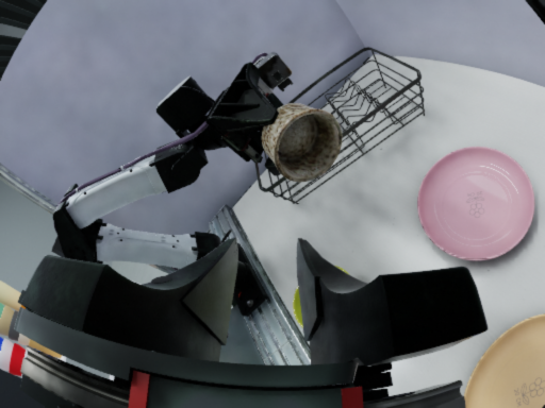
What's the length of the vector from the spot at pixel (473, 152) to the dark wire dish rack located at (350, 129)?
Around 229 millimeters.
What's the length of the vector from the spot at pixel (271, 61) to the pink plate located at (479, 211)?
Around 385 millimeters.
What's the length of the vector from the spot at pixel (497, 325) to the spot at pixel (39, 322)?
Around 412 millimeters.
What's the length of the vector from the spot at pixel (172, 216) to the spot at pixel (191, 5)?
Around 625 millimeters.
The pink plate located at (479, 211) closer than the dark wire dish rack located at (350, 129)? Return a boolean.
True
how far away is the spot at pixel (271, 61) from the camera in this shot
Depth: 314 millimeters.
